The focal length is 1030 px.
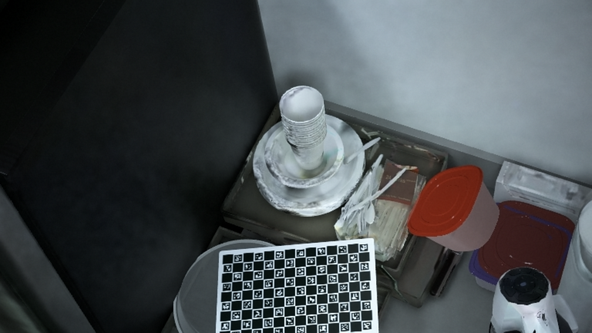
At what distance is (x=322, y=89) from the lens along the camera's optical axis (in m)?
2.115

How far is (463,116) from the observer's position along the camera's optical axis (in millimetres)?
1973

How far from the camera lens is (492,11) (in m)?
1.689

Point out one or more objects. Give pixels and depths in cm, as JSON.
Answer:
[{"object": "white plastic utensil", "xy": [358, 193], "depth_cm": 201.7}, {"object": "red lidded container", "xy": [470, 234], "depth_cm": 189.8}]

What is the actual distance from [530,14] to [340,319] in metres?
0.638

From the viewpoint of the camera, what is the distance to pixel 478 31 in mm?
1745

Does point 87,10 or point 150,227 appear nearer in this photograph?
point 87,10

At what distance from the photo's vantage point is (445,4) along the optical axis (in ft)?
5.657

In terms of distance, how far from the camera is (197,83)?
1.777m

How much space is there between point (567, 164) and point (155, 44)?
84.1cm

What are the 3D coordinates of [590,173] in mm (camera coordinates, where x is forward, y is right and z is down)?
(1948, 556, 12)

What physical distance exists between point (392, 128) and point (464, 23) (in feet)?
1.289

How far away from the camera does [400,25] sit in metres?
1.824

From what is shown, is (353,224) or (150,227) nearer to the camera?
(150,227)

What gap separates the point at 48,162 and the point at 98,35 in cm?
18.7

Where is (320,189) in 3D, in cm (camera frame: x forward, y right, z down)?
(206.6, 4.9, 4.6)

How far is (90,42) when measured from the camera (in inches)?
56.02

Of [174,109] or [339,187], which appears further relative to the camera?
[339,187]
